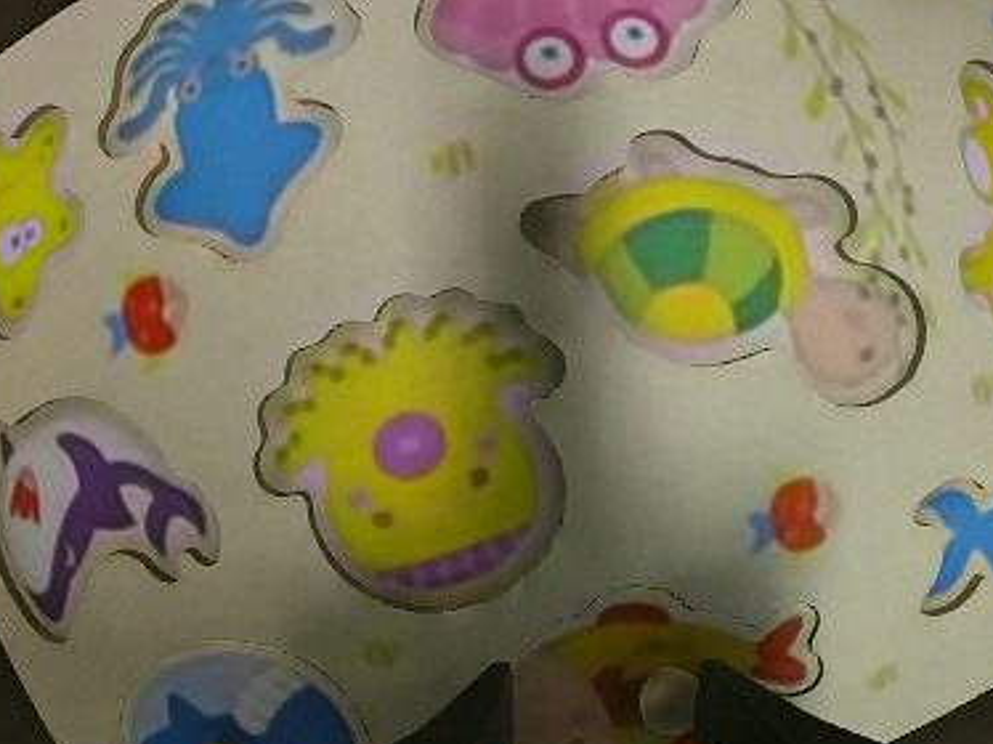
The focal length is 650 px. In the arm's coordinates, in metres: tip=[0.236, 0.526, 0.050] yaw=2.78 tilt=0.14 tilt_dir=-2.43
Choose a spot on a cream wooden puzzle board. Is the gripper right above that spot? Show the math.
Cream wooden puzzle board: pixel (816, 187)
Where the gripper would land: (593, 645)
Error right in the image ≈ 0.044 m
Error up in the image ≈ 0.089 m
Image right, in the arm's axes = (cos(yaw), sin(yaw)) = (cos(2.78), sin(2.78)) = (-0.935, 0.354)
Image up, in the arm's axes = (-sin(yaw), cos(yaw)) = (-0.354, -0.935)
Move = error right * image right + error up * image up = 0.044 * (-0.935, 0.354) + 0.089 * (-0.354, -0.935) = (-0.073, -0.068) m
Goal = tip + move = (0.236, 0.526) + (-0.073, -0.068) = (0.163, 0.458) m
Distance to move = sqrt((-0.073)^2 + (-0.068)^2) = 0.100 m
Lined up (within 0.02 m)? 0.100 >= 0.02, so no
